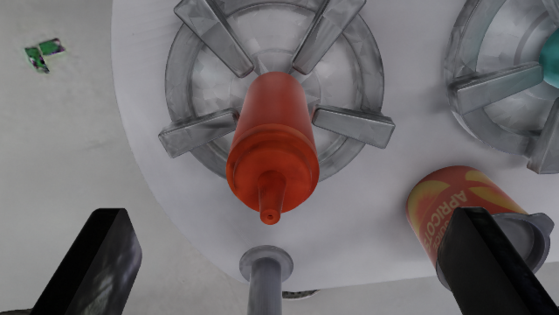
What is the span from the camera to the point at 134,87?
0.686 feet

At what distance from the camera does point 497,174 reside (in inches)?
9.44

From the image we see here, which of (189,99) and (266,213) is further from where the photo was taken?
(189,99)

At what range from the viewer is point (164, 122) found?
0.220 metres

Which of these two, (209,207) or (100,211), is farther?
(209,207)

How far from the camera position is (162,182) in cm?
24.0

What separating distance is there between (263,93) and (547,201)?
0.236m

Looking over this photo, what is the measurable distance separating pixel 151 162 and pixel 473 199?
20.8 centimetres

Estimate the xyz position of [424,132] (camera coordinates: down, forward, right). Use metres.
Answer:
(-0.017, 0.224, 0.096)

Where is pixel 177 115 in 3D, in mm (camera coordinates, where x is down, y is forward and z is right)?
(-25, 206, -62)

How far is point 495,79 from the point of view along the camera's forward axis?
183 millimetres

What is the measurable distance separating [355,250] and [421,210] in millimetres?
69

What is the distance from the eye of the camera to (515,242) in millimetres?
204

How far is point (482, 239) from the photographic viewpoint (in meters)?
0.077

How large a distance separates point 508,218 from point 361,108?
0.106 m

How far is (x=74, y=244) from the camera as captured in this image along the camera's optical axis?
76 mm

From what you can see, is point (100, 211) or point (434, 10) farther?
point (434, 10)
